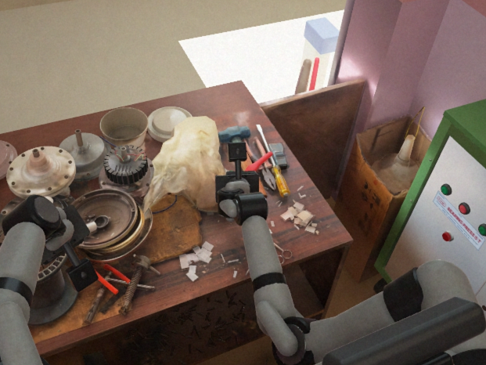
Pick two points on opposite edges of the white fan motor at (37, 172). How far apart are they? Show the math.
Real size ≈ 17.4 cm
Edge pixels: (6, 174), (75, 170)
Size in pixels = √((75 - 6)² + (174 - 170)²) = 69 px
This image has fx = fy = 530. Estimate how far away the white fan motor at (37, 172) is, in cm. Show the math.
Depth = focal length × real size / size in pixels = 530 × 17.4 / 69 = 133.7 cm
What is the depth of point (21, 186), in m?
1.33
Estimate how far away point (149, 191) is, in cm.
133.3
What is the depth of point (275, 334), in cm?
87.4
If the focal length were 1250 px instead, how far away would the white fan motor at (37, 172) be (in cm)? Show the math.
Depth = focal length × real size / size in pixels = 1250 × 17.4 / 69 = 315.2 cm
